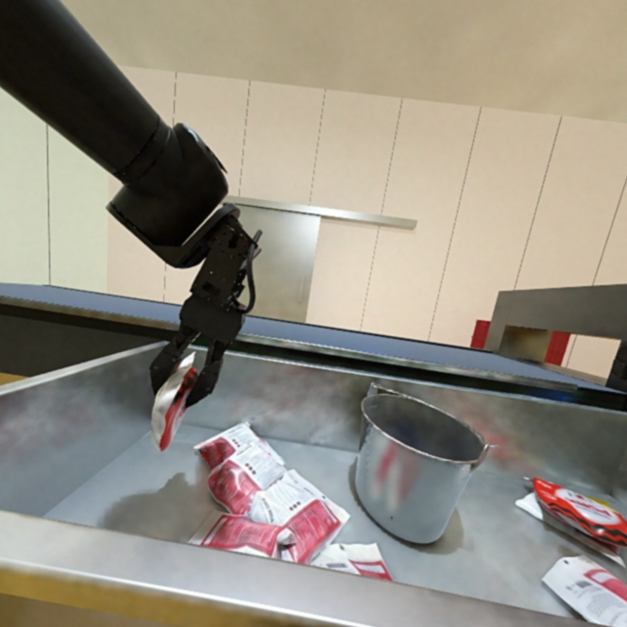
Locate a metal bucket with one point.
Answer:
(415, 475)

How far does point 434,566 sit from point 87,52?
738 millimetres

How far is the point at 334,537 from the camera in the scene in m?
0.36

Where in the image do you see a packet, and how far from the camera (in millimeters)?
(167,415), 257 millimeters

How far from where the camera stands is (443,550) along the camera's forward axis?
37.2cm

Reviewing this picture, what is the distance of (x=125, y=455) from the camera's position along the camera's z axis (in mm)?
444

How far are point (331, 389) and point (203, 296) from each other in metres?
0.43

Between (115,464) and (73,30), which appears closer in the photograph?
(73,30)

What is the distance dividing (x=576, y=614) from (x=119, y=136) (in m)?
0.84

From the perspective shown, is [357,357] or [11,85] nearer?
[11,85]

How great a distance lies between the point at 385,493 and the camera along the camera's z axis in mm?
383

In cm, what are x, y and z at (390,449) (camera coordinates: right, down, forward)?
(13.1, 24.7, 37.4)

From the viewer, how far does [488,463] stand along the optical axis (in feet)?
1.94

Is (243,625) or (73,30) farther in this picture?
(73,30)

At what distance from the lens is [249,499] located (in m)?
0.38

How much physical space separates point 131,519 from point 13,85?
54.2cm

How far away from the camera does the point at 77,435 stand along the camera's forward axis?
346 millimetres

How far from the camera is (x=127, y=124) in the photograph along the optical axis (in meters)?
0.19

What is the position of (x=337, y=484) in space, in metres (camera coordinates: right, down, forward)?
(0.050, 0.402, 0.473)
